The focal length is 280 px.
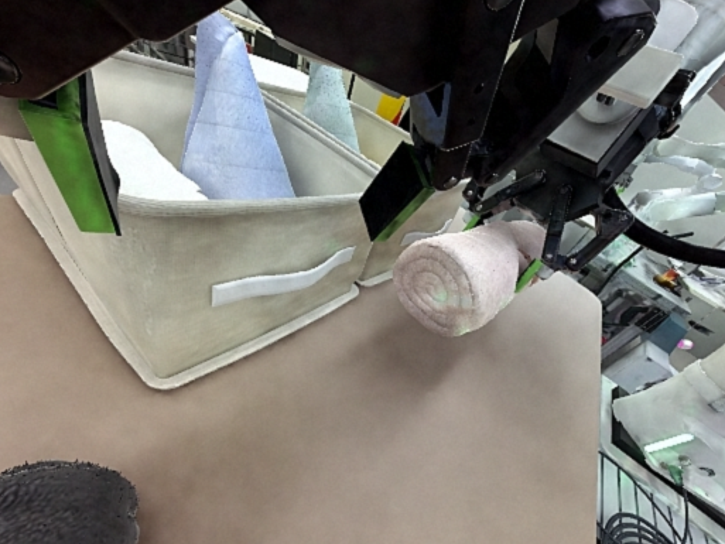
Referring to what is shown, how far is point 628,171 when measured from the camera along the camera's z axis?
134.7 cm

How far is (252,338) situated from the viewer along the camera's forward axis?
0.26 m

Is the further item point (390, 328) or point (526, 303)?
point (526, 303)

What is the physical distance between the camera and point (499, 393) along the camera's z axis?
0.29m

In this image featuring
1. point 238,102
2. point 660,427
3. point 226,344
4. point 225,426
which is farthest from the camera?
point 660,427

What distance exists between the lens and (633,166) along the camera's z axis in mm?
1331

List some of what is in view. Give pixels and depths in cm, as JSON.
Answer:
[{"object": "pink rolled towel", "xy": [450, 287], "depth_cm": 19.3}]

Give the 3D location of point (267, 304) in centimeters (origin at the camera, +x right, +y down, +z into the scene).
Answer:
(-7.2, 3.0, 23.6)

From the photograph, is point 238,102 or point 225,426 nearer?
point 225,426

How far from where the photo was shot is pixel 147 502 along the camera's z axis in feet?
0.53

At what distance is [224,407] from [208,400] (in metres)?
0.01

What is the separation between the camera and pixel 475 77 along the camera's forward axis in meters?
0.06

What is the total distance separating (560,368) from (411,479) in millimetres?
295

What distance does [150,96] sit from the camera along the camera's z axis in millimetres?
353

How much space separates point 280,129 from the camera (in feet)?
1.20

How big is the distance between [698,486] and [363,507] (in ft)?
2.12

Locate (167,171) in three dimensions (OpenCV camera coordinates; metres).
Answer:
(-0.162, -0.082, 0.275)

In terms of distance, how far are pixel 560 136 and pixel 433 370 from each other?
0.793 feet
